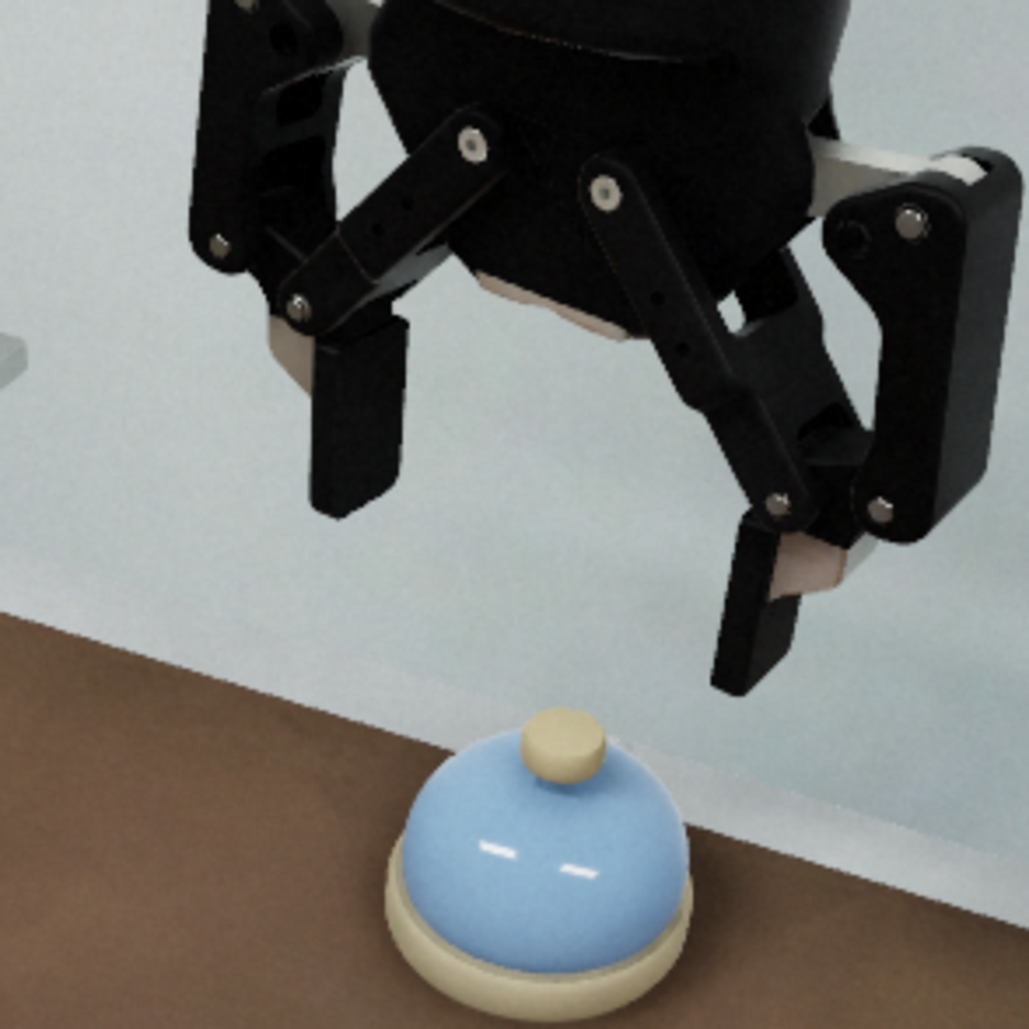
How wide does the hand have to open to take the small light blue dome? Use centimeters. Answer in JSON.
=> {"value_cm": 6.4}
How far into the scene is the small light blue dome, counting from the camera? Use centimeters. Answer in JSON.
=> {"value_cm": 35.6}
